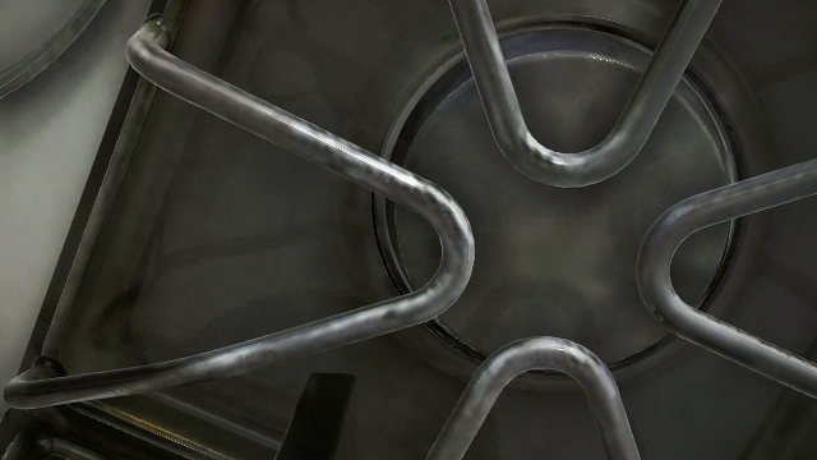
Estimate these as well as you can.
**Question:** lateral/vertical alignment correction for the grate located at (273, 123)
A) right: 68 mm; up: 38 mm B) right: 68 mm; down: 38 mm C) left: 68 mm; up: 38 mm D) left: 68 mm; down: 38 mm
**Answer:** C

**Question:** Does the point at (481, 428) appear on the left or right relative to the tool tip?
A) right B) left
**Answer:** B

**Question:** Give the lateral move that would center the gripper on the point at (308, 188).
A) left: 70 mm B) right: 70 mm
**Answer:** A

**Question:** Gripper aimed at the point at (507, 120), within 17 mm?
A) No B) Yes
**Answer:** A

**Question:** As seen by the hand camera, should the hand move up or down to line up on the point at (481, 428)?
A) down B) up
**Answer:** A

**Question:** find the forward offset of the grate located at (273, 123) from the fingertips along the gripper's axis
A) 56 mm B) 35 mm
**Answer:** A

**Question:** How far into the scene is the point at (308, 188), counting from the camera?
A) 583 mm B) 60 mm C) 274 mm D) 129 mm
**Answer:** C

